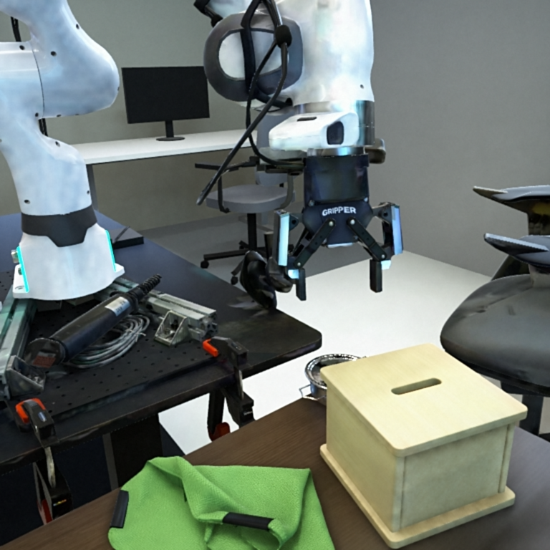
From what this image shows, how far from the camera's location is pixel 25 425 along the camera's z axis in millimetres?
660

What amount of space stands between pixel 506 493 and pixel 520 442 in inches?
4.19

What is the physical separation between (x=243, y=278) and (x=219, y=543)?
551 mm

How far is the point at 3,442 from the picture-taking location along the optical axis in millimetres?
646

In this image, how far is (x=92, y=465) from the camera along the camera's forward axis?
1273mm

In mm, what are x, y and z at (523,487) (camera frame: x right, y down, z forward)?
(259, 221, 569)

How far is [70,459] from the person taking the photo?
1296 mm

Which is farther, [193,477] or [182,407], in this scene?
[182,407]

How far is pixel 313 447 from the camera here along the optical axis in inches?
25.07

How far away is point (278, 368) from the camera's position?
2236 mm

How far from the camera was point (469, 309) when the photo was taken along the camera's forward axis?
1440 mm

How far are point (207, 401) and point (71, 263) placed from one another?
1.243 meters

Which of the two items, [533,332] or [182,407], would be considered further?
[182,407]

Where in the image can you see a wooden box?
[455,441]

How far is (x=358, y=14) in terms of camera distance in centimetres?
54.4

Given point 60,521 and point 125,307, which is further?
point 125,307

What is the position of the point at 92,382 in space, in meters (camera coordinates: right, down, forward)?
(-0.249, 0.147, 0.747)

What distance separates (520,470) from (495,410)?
5.22 inches
